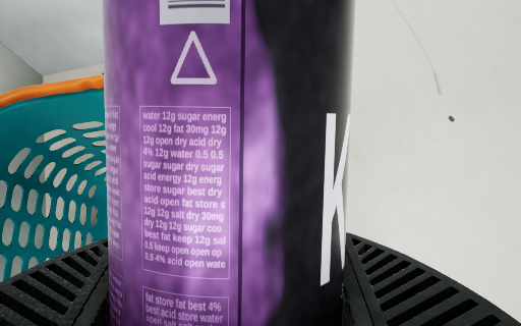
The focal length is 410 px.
The forward distance from the fingertips along the gripper's pointing direction to the teal basket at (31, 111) is 216 millimeters.
Aiming the tool tip at the teal basket without moving forward requires 179 millimeters left and 5 millimeters up.
